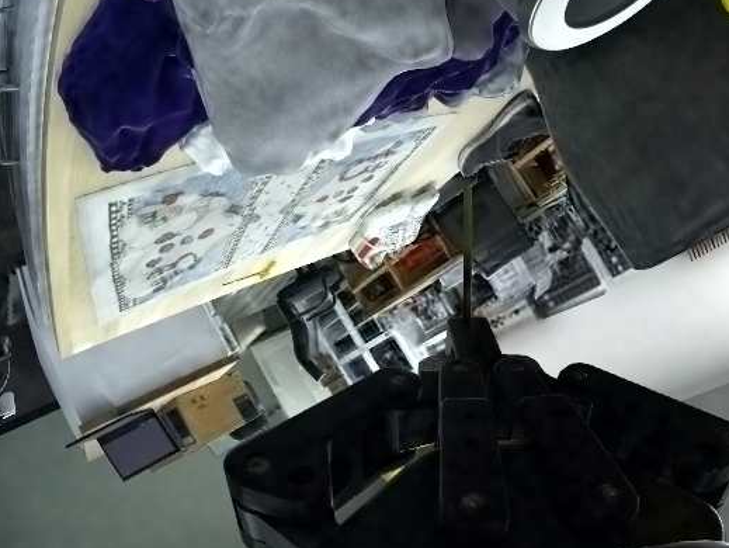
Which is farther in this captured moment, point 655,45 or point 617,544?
point 655,45

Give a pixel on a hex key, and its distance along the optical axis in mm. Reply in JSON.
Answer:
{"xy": [469, 297], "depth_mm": 162}

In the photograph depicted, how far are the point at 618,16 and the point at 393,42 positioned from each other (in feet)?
0.338

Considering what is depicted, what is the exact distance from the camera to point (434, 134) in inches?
25.81

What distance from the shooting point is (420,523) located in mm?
74

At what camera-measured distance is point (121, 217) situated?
1.288 ft

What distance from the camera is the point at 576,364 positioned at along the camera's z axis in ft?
0.399

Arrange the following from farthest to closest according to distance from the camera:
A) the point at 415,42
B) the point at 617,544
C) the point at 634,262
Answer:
the point at 634,262, the point at 415,42, the point at 617,544

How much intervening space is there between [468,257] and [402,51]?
4.07 inches

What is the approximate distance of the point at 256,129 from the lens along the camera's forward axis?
19.5cm

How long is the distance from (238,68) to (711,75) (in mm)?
375

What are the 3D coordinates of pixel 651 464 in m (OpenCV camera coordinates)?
(0.080, 0.054, 0.101)

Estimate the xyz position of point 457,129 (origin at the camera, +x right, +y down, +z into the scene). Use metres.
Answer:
(0.148, -0.234, 0.698)

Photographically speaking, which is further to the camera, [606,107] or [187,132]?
[606,107]

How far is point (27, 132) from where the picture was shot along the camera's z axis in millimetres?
288

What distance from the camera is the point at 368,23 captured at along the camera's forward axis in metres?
0.174

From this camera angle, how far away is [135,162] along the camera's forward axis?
30.2 cm

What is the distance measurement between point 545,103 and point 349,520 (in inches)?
17.14
